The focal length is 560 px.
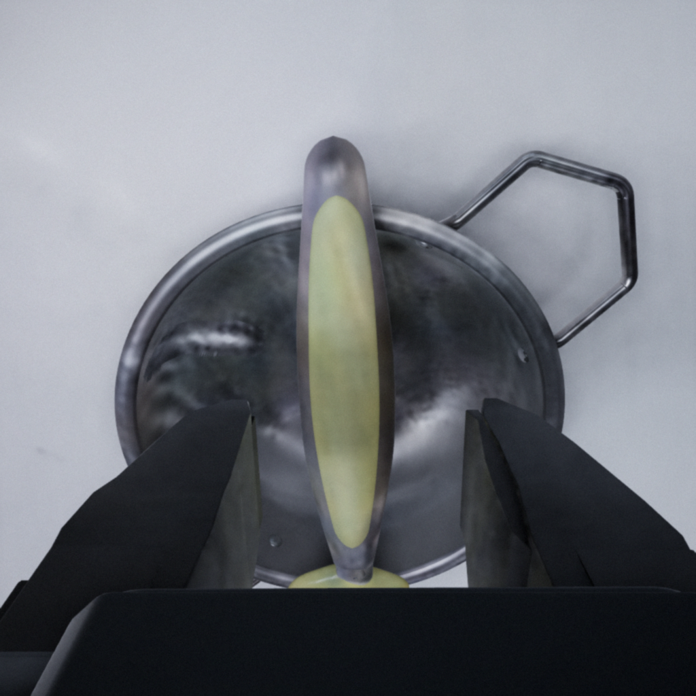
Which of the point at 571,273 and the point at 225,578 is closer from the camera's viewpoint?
the point at 225,578

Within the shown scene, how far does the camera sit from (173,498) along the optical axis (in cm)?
6.3

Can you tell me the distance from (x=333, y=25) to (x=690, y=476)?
0.511 feet

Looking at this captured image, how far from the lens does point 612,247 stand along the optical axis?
139 millimetres

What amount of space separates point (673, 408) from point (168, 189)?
5.74 inches

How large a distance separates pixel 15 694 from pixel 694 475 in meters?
0.177

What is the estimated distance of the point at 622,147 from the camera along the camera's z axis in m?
0.130

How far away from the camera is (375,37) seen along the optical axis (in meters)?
0.121

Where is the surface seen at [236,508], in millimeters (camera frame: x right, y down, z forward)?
(-14, 21, 72)

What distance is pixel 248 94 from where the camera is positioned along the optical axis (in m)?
0.125

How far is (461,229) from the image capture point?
13.7 cm

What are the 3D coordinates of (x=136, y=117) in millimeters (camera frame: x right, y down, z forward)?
(-48, -52, 127)

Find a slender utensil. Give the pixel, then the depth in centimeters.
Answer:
(351, 290), 10.3 centimeters

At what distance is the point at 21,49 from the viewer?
0.122m

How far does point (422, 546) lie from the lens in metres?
0.146

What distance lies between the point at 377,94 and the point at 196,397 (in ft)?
0.280

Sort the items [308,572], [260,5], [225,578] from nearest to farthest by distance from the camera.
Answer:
1. [225,578]
2. [260,5]
3. [308,572]

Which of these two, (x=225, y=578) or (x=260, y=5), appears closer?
(x=225, y=578)
